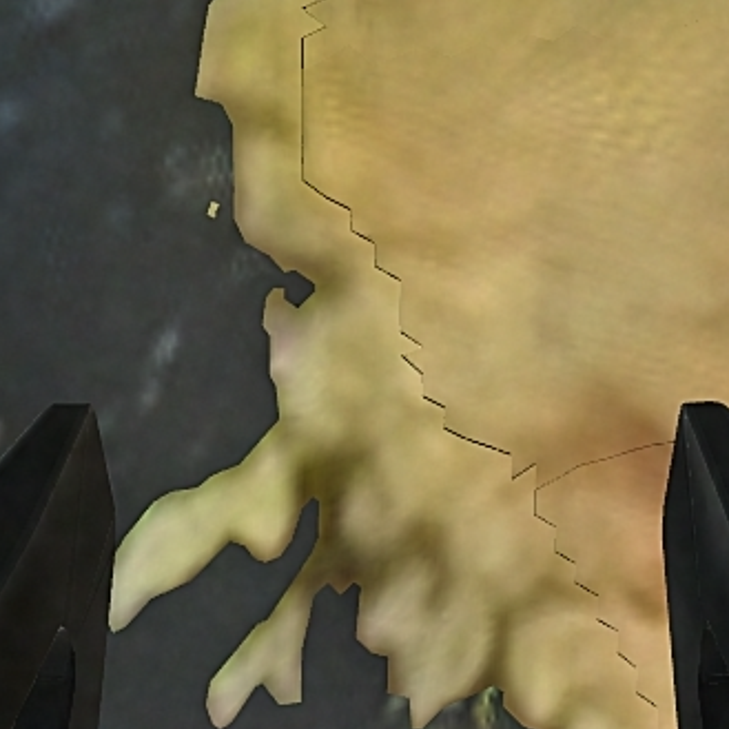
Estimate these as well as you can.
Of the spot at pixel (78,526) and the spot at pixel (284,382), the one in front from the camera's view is the spot at pixel (78,526).
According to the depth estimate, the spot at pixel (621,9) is 213 mm from the camera.
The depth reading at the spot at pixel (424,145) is 215 mm.
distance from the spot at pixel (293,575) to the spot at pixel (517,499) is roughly 39 mm
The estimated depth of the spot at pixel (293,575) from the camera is 237 mm.
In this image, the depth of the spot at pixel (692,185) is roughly 211 mm.
